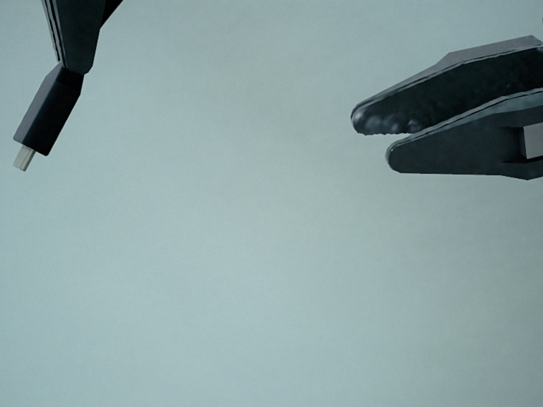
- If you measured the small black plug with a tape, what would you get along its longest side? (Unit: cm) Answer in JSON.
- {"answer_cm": 3.1}
